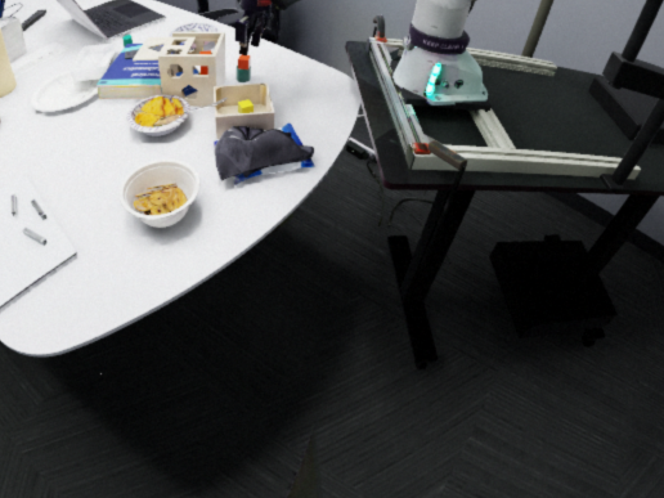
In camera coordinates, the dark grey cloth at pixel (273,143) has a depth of 88.6cm.
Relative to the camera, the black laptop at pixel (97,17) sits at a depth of 134.2cm.
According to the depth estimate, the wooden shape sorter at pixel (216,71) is 98.4cm from the camera.
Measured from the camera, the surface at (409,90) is 92.1cm away.
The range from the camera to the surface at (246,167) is 86.6cm.
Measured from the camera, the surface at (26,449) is 114.7cm away.
